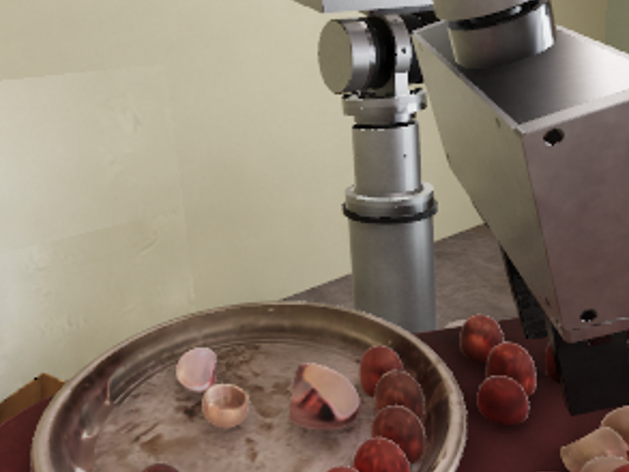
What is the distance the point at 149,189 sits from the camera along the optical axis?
5.697 feet

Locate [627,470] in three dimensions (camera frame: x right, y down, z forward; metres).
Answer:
(0.131, 0.097, 0.274)

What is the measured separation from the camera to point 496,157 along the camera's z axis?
0.197m

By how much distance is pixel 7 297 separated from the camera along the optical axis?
1537mm

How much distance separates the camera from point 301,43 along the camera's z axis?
77.87 inches

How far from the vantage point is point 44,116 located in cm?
146.5

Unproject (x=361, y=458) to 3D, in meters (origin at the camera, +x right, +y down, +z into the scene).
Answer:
(0.020, 0.114, 0.316)

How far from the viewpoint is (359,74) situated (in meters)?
0.736

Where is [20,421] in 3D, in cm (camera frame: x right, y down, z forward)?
(-21.7, 12.9, 38.5)

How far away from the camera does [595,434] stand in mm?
319

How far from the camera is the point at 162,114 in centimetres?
169.7

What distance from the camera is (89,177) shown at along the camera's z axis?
5.241ft
